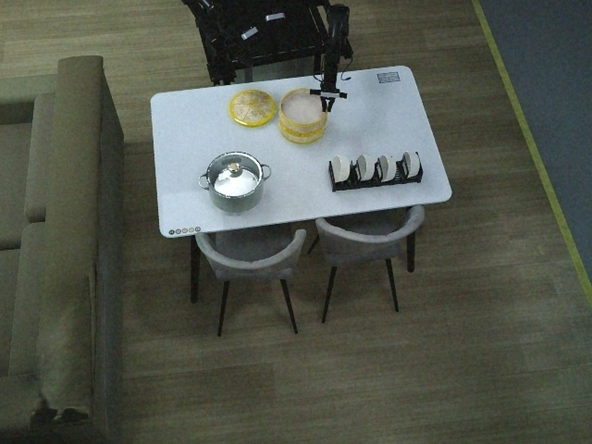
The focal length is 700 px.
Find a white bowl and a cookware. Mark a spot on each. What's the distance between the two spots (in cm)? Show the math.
White bowl: at (339, 166), depth ≈ 299.8 cm
Cookware: at (222, 170), depth ≈ 285.8 cm
Difference across the image ≈ 48.5 cm
Depth difference = 299.8 - 285.8 = 14.0 cm
Straight-line distance = sqrt(difference across the image^2 + depth difference^2) = sqrt(48.5^2 + 14.0^2) = 50.5 cm
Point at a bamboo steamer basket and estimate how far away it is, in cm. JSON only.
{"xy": [286, 121], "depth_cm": 304.6}
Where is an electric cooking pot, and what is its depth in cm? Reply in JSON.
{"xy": [259, 192], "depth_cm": 288.3}
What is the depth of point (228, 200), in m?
2.83
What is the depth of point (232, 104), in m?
3.22
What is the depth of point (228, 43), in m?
3.27
